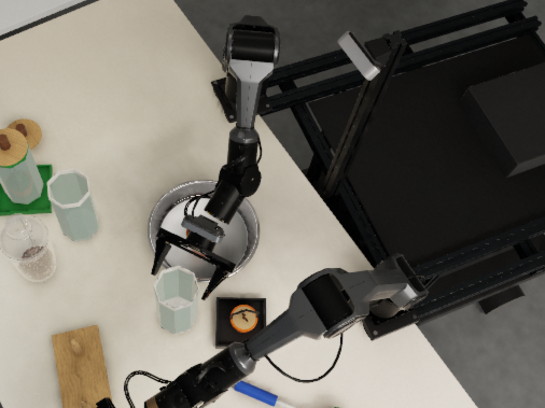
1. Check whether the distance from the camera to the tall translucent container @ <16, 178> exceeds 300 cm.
No
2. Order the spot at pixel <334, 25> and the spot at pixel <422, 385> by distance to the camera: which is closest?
The spot at pixel <422, 385>
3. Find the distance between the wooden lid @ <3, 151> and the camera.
About 131 cm
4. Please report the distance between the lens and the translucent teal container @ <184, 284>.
About 133 cm
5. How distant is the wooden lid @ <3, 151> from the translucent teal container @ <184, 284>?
About 44 cm
